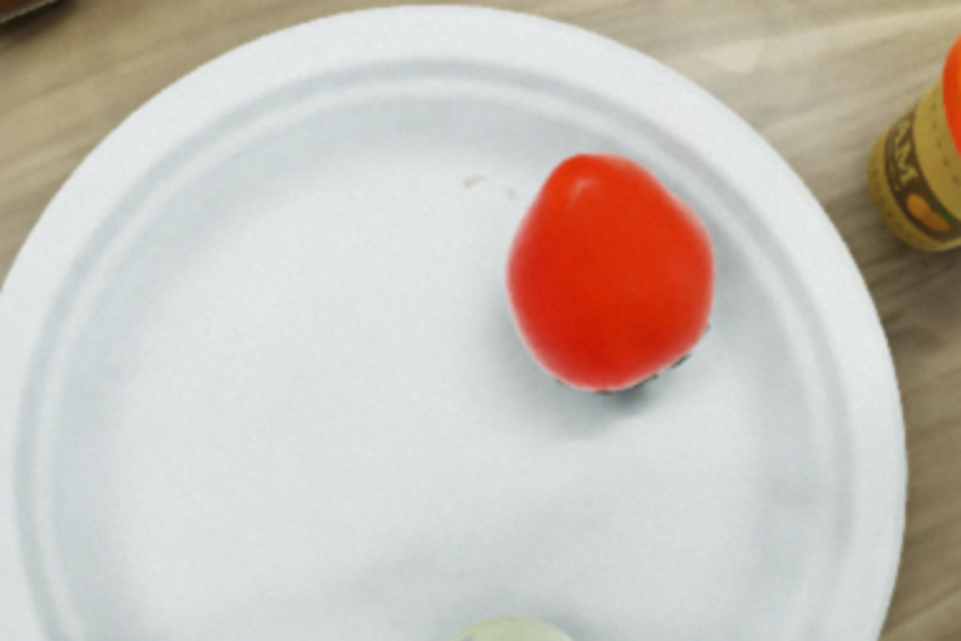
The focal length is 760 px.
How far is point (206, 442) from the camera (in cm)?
17.0
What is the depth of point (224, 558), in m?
0.166
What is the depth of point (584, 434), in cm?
17.1
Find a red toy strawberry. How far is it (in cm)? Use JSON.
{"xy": [614, 307], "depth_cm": 13.3}
